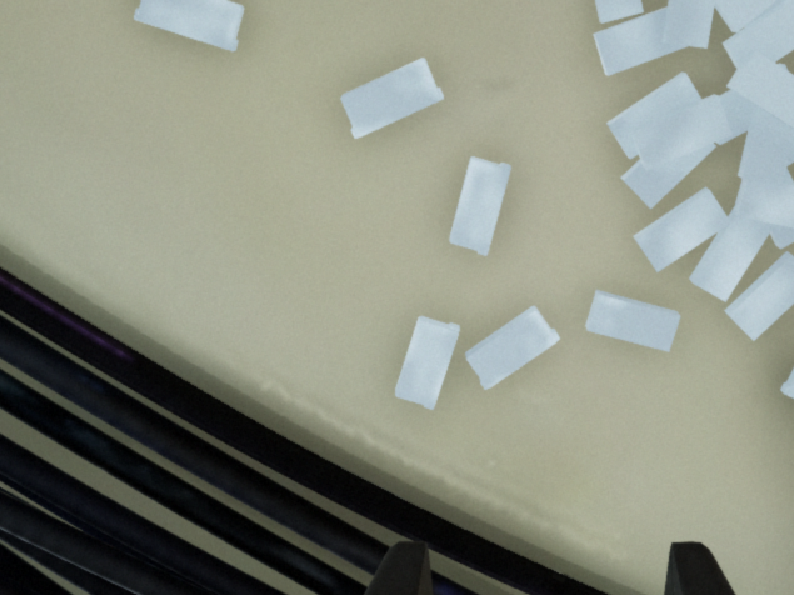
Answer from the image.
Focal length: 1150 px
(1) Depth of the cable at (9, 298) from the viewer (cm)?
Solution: 17.0cm.
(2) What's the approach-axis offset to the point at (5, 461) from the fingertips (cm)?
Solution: 5.0cm.
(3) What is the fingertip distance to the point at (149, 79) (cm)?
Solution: 10.2cm.
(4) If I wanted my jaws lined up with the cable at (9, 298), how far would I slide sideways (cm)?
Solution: Left by 7.9cm.
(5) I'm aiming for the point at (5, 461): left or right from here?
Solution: Left.
